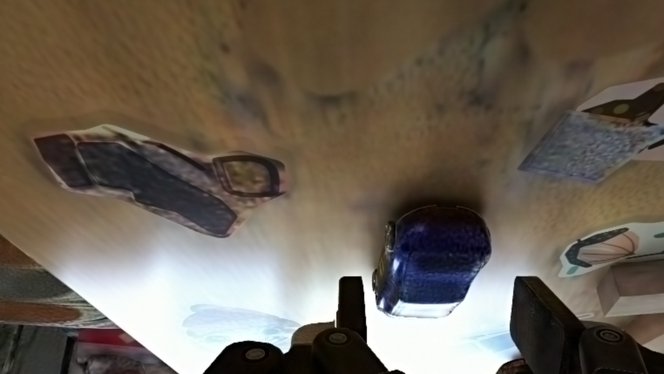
<question>the point at (239, 236) relative to the jaws, all three axes please
Give it in centimetres.</question>
<answer>Left 6.7 cm, up 1.4 cm, forward 2.5 cm</answer>
<question>Compute the displacement from the fingertips to the point at (231, 242) in the end-effector frame. Give it in centimetres.</question>
<answer>Left 7.1 cm, up 1.0 cm, forward 2.8 cm</answer>
